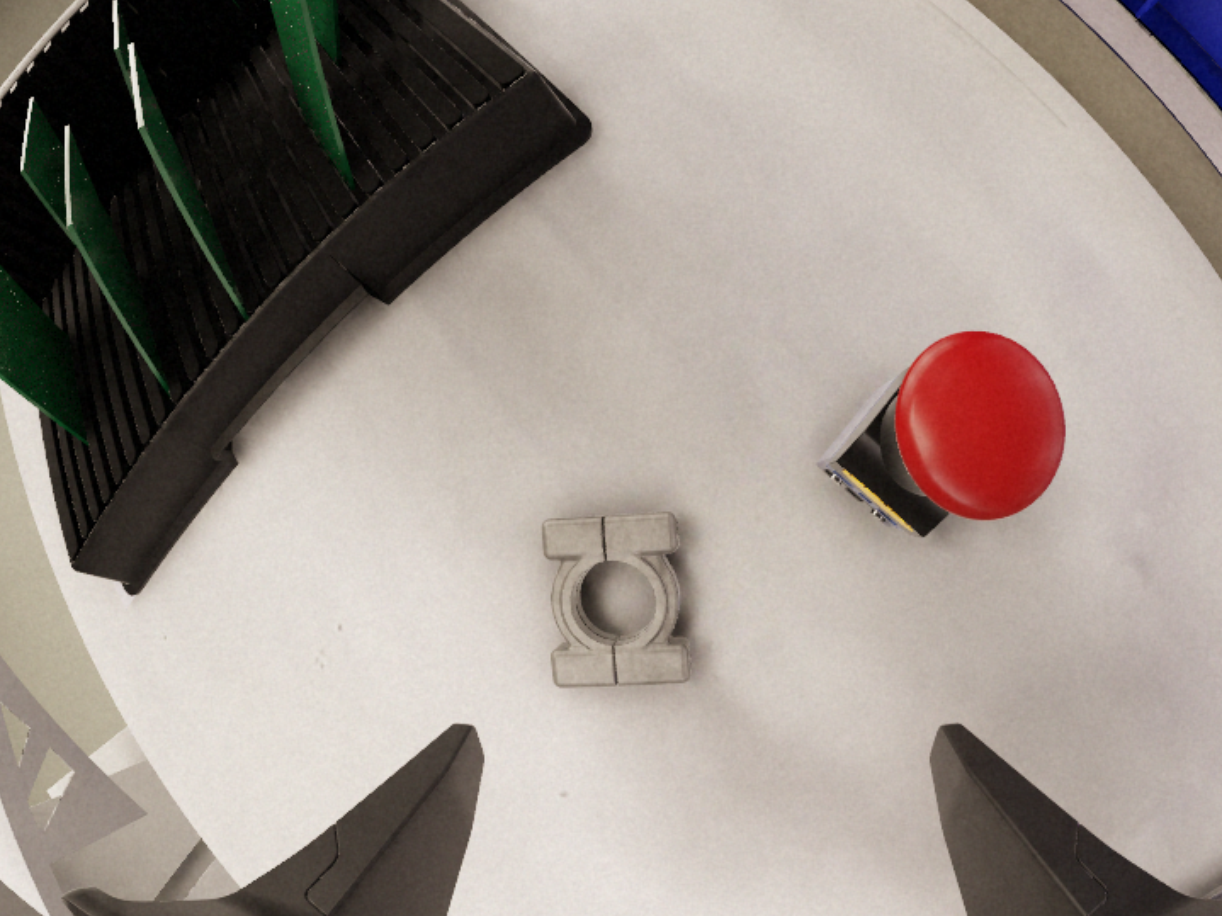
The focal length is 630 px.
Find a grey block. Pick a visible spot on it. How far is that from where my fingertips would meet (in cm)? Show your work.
Where the fingertips would meet: at (707, 755), depth: about 10.7 cm
Grey block: at (650, 661), depth: about 16.6 cm
Ahead = object depth - fingertip depth = 16.6 - 10.7 = 5.9 cm
Right of the fingertips: about -1.6 cm
Down from the fingertips: about 0.1 cm
Straight-line distance = sqrt(ahead^2 + right^2 + down^2) = sqrt(5.9^2 + (-1.6)^2 + 0.1^2) = 6.1 cm
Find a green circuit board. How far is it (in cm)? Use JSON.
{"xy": [198, 230], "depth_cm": 12.0}
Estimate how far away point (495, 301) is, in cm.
18.9
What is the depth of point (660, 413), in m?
0.19
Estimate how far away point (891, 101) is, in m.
0.20
